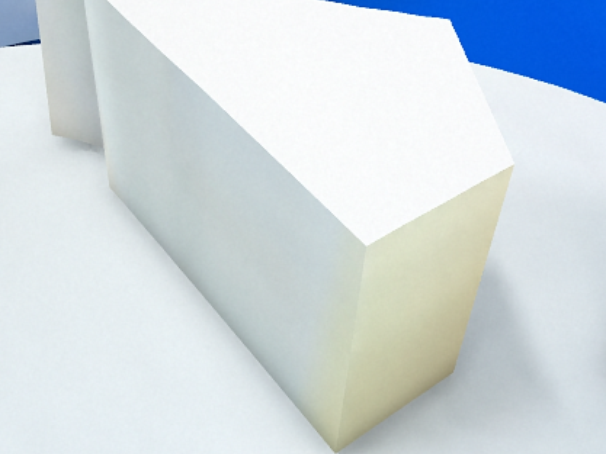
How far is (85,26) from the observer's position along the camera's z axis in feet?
1.30

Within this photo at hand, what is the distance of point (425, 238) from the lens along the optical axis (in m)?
0.27

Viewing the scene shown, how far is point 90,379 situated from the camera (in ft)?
1.15

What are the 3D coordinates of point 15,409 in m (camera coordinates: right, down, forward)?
(-0.106, 0.068, 0.340)

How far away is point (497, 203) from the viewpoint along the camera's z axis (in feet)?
0.95

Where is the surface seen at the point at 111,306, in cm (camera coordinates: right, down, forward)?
(-7.9, 3.3, 37.6)

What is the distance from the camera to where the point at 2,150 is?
1.454 feet

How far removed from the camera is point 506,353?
36.6 cm

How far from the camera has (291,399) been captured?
1.130 feet

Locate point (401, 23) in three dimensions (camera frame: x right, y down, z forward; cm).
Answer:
(3.6, -7.5, 33.3)

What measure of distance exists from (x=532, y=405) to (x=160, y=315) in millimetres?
153

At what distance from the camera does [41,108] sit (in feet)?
1.54

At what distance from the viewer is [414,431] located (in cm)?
33.8

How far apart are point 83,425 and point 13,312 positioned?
6.4 centimetres
